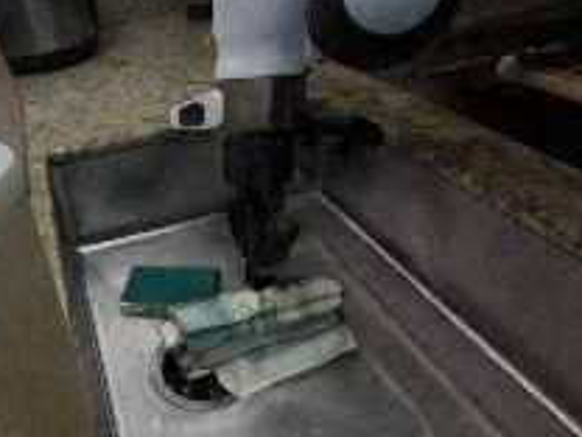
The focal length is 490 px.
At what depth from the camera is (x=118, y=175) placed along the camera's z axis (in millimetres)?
629

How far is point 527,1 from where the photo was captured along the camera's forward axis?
111.3 cm

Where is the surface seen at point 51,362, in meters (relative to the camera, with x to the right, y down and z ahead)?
(-0.114, 0.068, 0.203)

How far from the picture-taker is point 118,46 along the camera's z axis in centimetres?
98.8

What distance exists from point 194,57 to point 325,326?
0.574 meters

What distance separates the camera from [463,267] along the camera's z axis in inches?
22.71

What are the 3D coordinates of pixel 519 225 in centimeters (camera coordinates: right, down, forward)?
(17.8, 1.1, 50.7)

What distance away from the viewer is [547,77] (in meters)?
0.829

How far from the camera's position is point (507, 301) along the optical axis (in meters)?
0.535

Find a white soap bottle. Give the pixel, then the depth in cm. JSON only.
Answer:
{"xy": [6, 354], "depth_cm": 18.1}

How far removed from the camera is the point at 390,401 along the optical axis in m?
0.499

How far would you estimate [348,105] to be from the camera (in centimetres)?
69.5

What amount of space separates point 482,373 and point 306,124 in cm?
29.4
